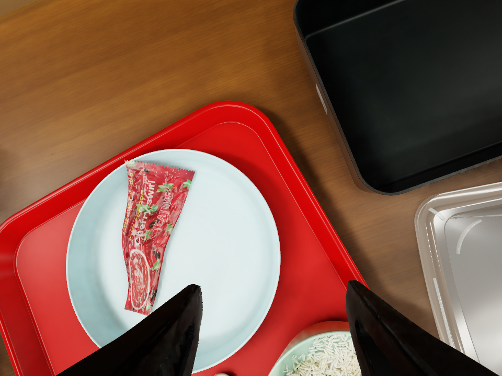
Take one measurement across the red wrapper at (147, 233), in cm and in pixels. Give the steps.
True span ≈ 13.4 cm
Opposite edges: (134, 311), (160, 165)
Apparent span = √((160 - 134)² + (311 - 165)²) = 148 px
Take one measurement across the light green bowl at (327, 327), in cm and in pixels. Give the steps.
True span ≈ 6.3 cm
Opposite edges: (274, 365), (343, 321)
Apparent span = √((343 - 274)² + (365 - 321)²) = 82 px
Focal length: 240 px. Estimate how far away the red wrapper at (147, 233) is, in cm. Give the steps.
Distance from the camera = focal length · true span / apparent span = 240 · 13.4 / 148 = 21.7 cm
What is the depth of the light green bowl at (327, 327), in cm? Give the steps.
Distance from the camera = focal length · true span / apparent span = 240 · 6.3 / 82 = 18.4 cm
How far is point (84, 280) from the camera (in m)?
0.216
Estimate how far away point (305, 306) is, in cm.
21.2
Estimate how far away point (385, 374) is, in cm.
7.1
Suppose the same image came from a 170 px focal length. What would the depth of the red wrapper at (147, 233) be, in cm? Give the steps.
Distance from the camera = focal length · true span / apparent span = 170 · 13.4 / 148 = 15.4 cm
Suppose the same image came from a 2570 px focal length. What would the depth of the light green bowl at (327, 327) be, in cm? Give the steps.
Distance from the camera = focal length · true span / apparent span = 2570 · 6.3 / 82 = 197.5 cm
